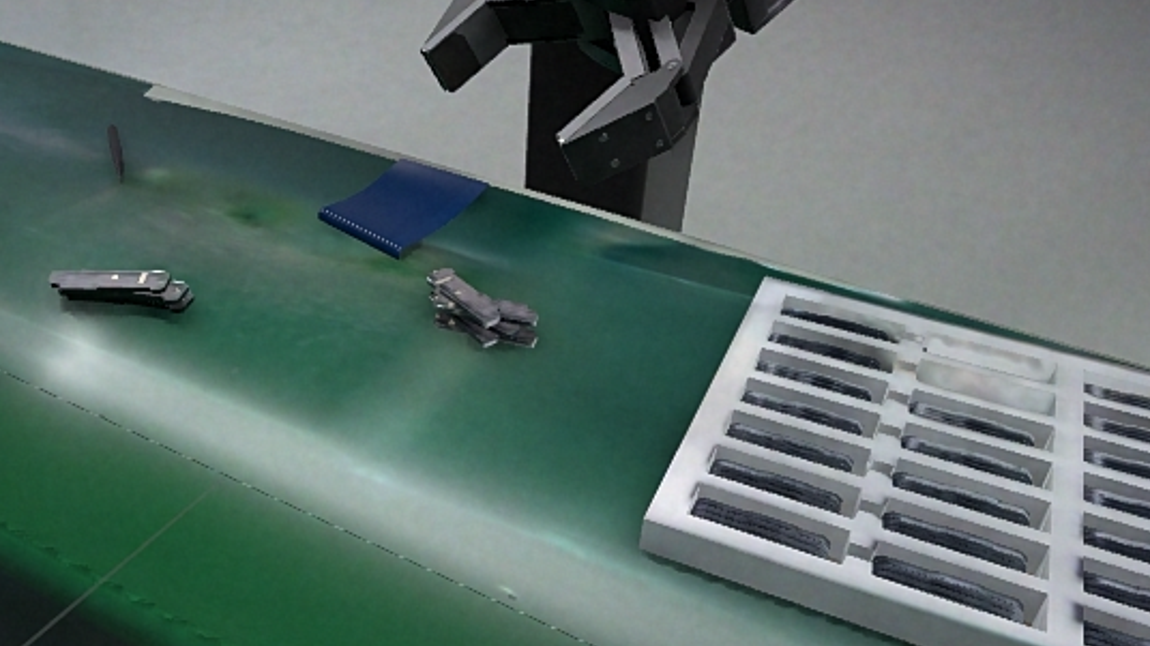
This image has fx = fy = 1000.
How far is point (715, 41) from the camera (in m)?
0.416
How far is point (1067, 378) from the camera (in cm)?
60.2
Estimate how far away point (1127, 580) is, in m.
0.484
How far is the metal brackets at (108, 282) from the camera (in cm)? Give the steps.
Physical size ≈ 7.7 cm
Endpoints: (49, 282), (168, 282)
Size in pixels = 168 - 49 = 119 px
Distance = focal length * physical size / size in pixels = 1000 * 7.7 / 119 = 64.7 cm
